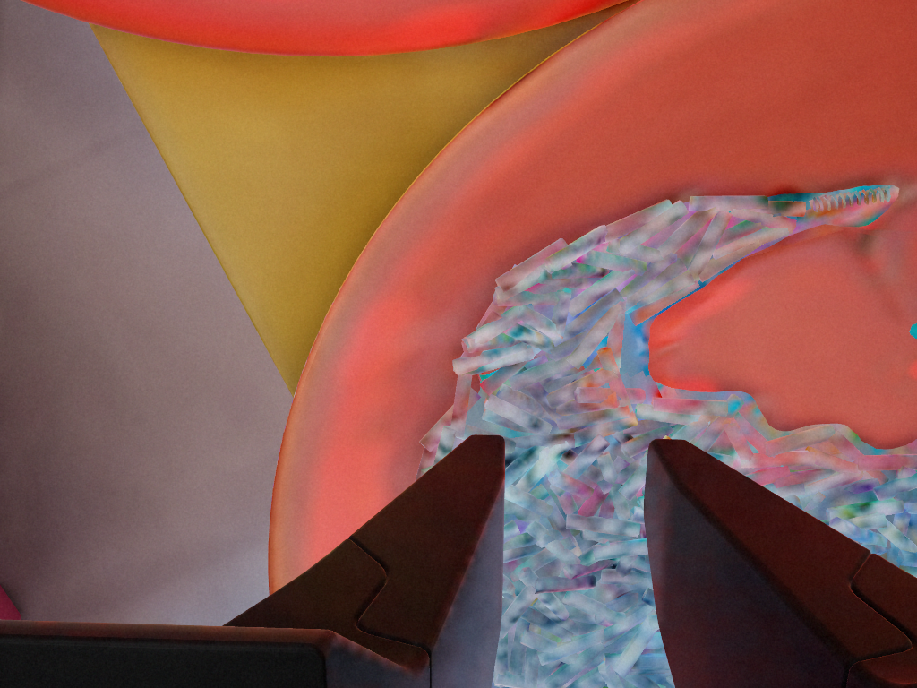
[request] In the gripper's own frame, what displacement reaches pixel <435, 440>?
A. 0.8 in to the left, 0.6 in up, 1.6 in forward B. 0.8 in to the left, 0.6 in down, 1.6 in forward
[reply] B
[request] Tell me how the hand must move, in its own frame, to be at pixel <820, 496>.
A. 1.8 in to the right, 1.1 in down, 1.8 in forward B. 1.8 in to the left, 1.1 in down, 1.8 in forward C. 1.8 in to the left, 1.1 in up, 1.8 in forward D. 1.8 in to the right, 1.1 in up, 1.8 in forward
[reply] A
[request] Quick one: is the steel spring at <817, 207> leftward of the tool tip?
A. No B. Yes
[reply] A
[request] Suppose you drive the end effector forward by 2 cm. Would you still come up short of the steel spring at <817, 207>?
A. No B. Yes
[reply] B
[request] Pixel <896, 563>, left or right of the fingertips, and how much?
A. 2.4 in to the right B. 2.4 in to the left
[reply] A
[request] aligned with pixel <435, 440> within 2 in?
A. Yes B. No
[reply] A
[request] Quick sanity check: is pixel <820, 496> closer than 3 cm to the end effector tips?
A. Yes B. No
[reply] B
